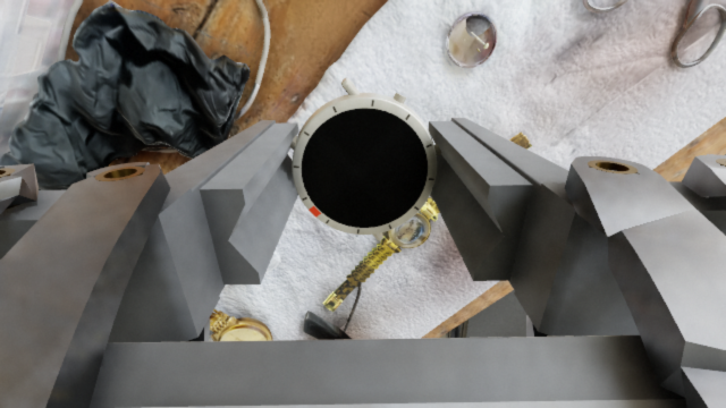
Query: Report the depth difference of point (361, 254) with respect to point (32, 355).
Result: 21.2 cm behind.
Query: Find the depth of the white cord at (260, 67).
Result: Roughly 18.2 cm.
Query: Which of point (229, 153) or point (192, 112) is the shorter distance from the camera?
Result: Pretty sure it's point (229, 153).
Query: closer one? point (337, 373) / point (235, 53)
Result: Point (337, 373), by the look of it.
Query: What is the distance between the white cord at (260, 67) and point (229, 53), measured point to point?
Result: Roughly 2.5 cm in a straight line.
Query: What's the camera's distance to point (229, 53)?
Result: Looks like 19.0 cm.
